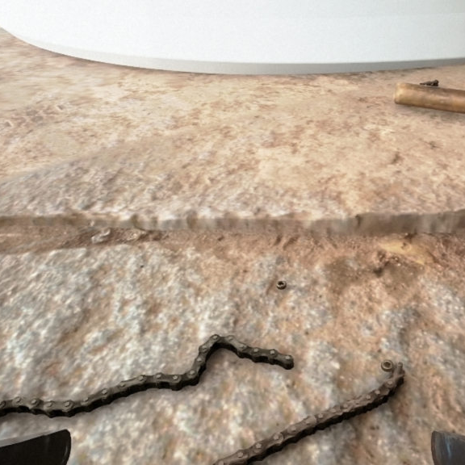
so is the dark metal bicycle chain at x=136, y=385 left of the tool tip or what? Yes.
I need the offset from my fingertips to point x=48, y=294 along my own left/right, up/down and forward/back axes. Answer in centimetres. left 20.7, up 2.1, forward 32.8
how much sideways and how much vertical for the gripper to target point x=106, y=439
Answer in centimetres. left 10.7, down 6.9
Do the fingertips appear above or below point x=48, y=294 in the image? Below.
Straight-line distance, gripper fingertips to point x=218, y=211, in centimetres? 40.6
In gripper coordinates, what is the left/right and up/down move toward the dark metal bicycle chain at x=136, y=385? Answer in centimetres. left 9.8, down 4.1
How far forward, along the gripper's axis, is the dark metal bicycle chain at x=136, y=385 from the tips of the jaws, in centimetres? 23.6
